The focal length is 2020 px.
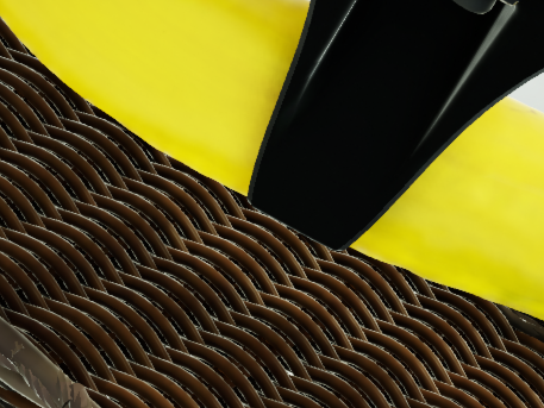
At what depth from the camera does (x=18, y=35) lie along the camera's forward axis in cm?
39.4

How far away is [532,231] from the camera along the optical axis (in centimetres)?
38.0

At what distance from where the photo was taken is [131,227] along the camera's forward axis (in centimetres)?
44.5

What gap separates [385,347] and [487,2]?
0.168m

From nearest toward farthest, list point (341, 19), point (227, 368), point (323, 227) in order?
point (341, 19) → point (323, 227) → point (227, 368)

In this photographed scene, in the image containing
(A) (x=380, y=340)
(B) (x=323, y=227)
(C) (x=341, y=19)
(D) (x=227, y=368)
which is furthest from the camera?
(A) (x=380, y=340)

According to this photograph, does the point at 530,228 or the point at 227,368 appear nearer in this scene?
the point at 530,228

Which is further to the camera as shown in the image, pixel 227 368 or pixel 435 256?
pixel 227 368

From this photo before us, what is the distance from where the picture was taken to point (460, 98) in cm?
35.2

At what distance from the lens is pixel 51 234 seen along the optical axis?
0.427m

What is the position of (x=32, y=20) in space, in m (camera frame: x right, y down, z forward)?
(-0.046, -0.035, 0.388)

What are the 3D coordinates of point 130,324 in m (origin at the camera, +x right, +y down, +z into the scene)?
(-0.029, 0.025, 0.418)

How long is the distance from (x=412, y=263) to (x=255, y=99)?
1.80 inches

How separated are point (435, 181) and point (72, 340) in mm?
83

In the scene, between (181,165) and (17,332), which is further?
(181,165)

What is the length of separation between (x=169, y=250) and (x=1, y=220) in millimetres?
38

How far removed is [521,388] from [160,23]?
13.8 cm

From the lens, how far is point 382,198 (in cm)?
36.9

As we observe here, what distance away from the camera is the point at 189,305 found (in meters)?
0.431

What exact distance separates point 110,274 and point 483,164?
0.093 m

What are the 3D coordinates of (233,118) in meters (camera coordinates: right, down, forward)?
(-0.007, -0.016, 0.374)

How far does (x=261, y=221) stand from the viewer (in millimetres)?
465

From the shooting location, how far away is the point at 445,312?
1.534 ft
